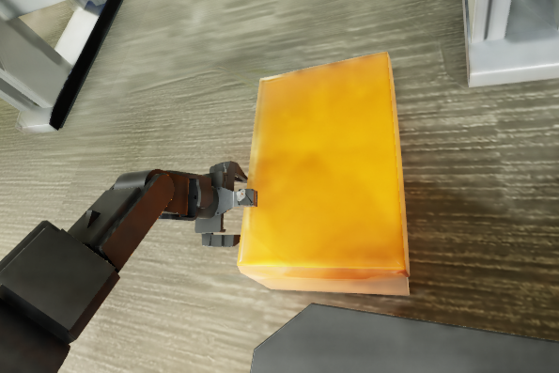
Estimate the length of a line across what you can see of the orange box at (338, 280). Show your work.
Physical size ~ 25.2 cm
Opposite edges: (248, 277), (408, 284)
Size in the image = sqrt((408 - 248)**2 + (284 - 277)**2) = 160 px
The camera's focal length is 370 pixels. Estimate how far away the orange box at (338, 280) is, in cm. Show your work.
Depth = focal length * physical size / size in the image = 370 * 25.2 / 160 = 58.3 cm
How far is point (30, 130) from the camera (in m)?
1.357
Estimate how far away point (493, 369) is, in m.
0.333
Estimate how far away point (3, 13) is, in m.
1.152
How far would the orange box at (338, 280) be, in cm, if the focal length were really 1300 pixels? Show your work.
Depth = focal length * physical size / size in the image = 1300 * 25.2 / 160 = 204.8 cm
